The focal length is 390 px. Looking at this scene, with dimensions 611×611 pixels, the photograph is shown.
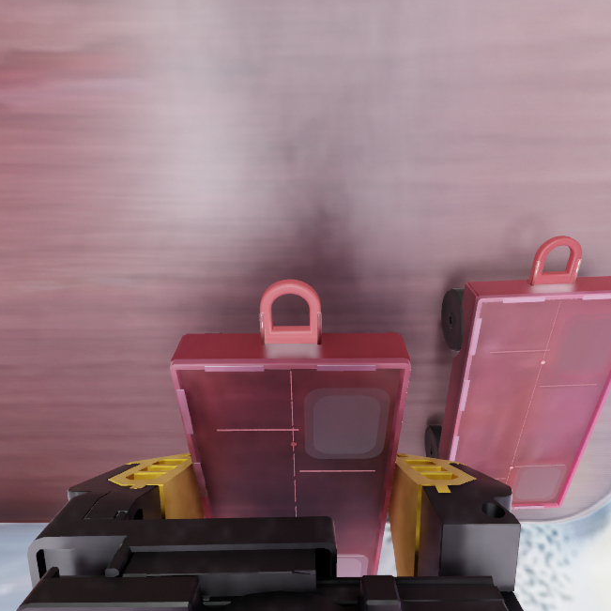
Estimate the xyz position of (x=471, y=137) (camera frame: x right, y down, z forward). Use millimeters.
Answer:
(76, -76, 179)

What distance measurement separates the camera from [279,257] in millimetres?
208

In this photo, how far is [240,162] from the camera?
0.185 metres

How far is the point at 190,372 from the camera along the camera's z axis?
0.123 m

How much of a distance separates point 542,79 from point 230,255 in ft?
0.534

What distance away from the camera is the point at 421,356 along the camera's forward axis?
239mm

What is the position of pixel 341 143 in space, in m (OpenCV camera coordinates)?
(0.016, -0.074, 0.180)

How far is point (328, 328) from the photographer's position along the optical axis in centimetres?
23.0

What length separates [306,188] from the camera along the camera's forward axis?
0.625ft

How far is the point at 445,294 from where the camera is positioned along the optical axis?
0.214 metres

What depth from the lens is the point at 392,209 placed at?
0.195 metres

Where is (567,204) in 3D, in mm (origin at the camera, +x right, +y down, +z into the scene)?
(129, -50, 193)

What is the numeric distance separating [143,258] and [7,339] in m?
0.104

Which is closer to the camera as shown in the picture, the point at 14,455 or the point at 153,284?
the point at 153,284

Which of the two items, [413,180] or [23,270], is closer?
[413,180]

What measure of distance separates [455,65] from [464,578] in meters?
0.181

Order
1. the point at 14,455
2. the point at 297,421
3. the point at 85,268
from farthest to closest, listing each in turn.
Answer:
the point at 14,455 → the point at 85,268 → the point at 297,421

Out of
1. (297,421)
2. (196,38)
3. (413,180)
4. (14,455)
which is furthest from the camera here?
(14,455)

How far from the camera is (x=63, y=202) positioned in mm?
195

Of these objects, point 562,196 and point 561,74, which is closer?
point 561,74

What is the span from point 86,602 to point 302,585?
0.042 meters

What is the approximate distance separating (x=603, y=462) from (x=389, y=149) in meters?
0.276

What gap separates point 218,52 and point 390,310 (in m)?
0.149
